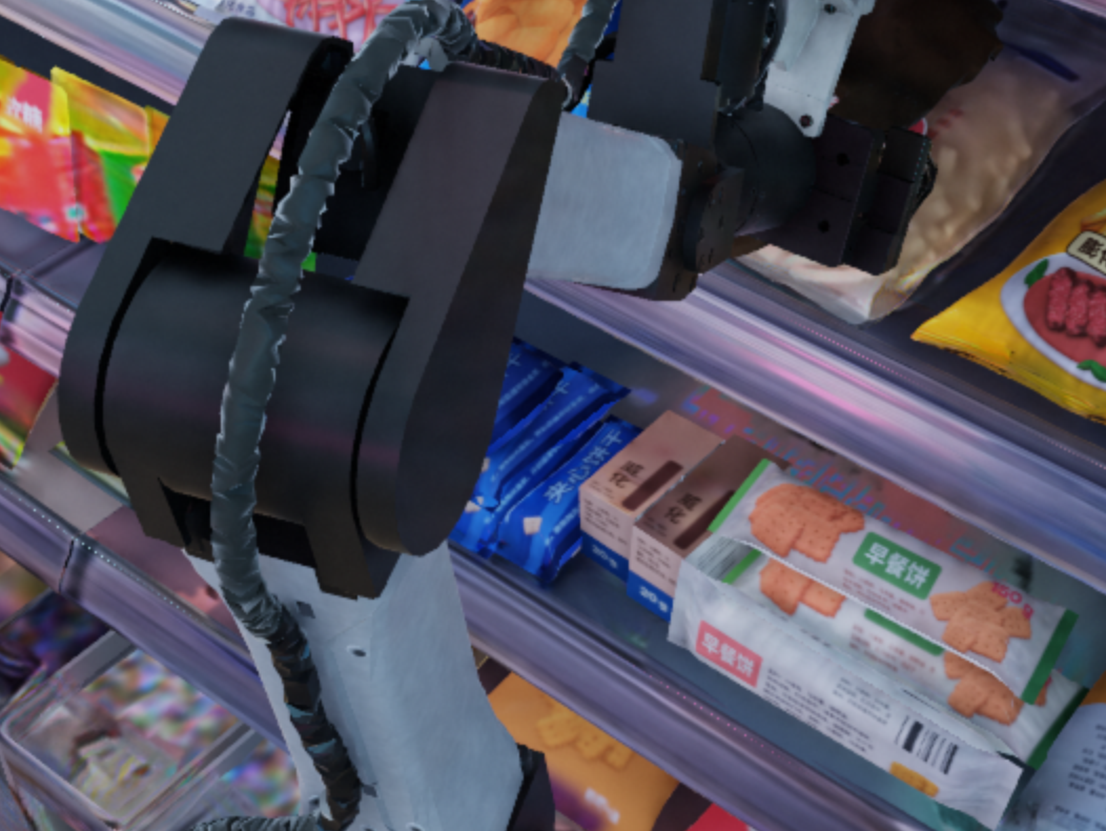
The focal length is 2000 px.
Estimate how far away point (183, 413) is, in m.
0.48
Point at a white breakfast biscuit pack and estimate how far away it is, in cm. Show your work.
Location: (779, 655)
Edge pixels: (675, 598), (1009, 797)
Size in pixels = √((1009 - 675)² + (797 - 598)²) = 389 px
Real size ≈ 22.8 cm
Depth = focal length · real size / size in pixels = 2000 · 22.8 / 389 = 117.2 cm
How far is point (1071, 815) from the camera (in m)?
1.08
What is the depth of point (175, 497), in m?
0.50
